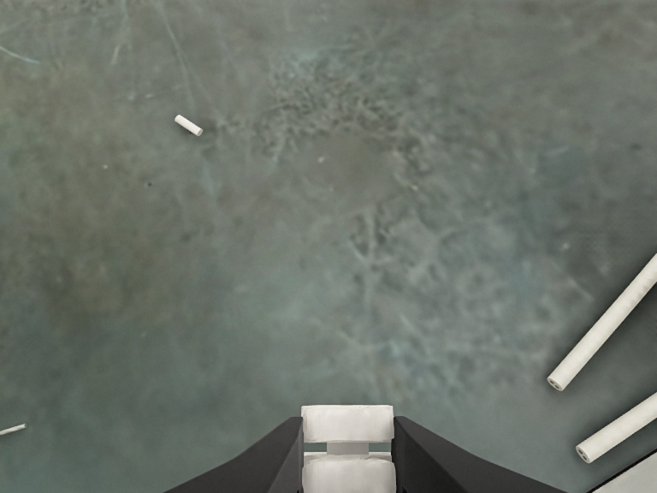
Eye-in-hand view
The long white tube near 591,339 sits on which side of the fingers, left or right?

Right.

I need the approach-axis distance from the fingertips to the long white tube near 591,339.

Approx. 64 millimeters.

